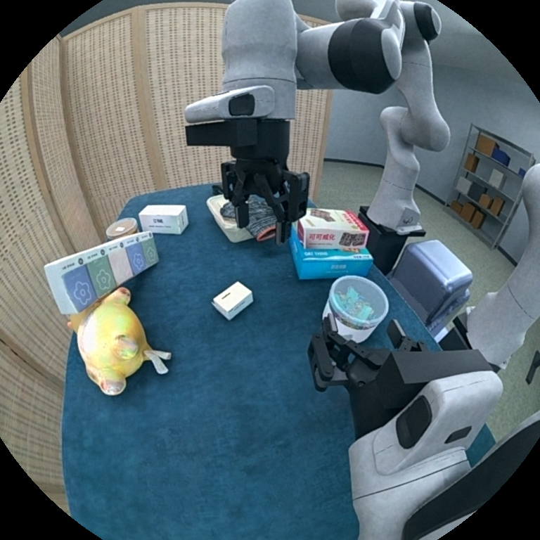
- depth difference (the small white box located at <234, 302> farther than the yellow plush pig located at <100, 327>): 14.4 cm
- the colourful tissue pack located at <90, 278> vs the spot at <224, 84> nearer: the spot at <224, 84>
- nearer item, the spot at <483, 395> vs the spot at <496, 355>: the spot at <483, 395>
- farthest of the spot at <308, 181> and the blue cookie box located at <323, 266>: the blue cookie box located at <323, 266>
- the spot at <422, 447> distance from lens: 6.8 cm
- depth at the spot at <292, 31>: 13.3 cm
